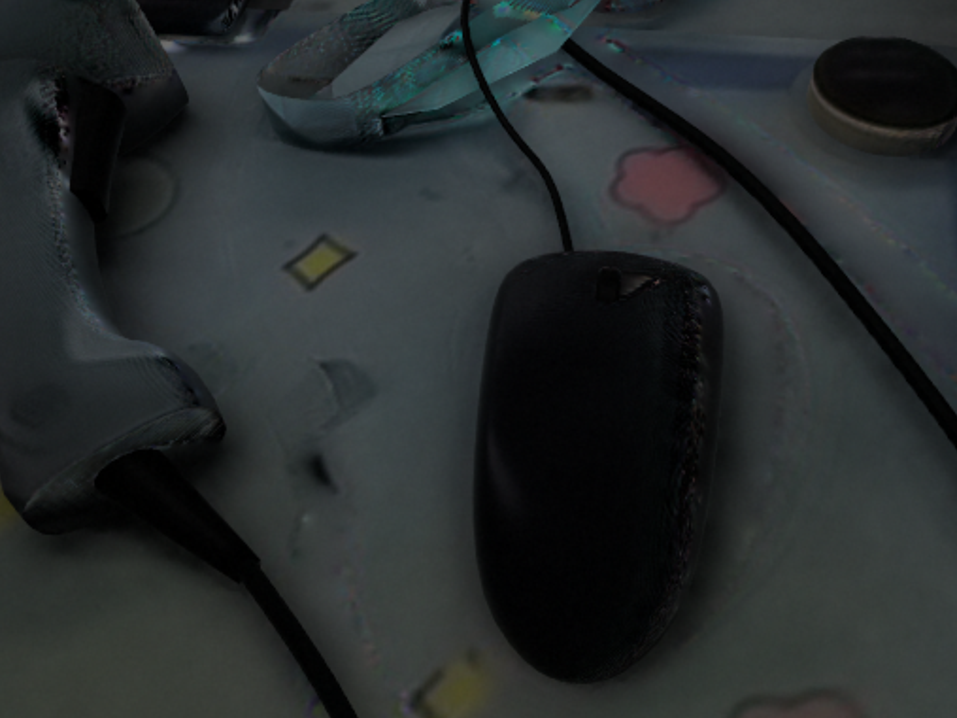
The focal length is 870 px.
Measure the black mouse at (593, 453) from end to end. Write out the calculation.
Real span ≈ 11.2 cm
Edges: (568, 681), (616, 251)
Span in the image = √((616 - 568)² + (681 - 251)²) = 433 px
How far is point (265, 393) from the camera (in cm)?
23.6
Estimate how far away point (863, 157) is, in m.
0.287
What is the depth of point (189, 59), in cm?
32.3
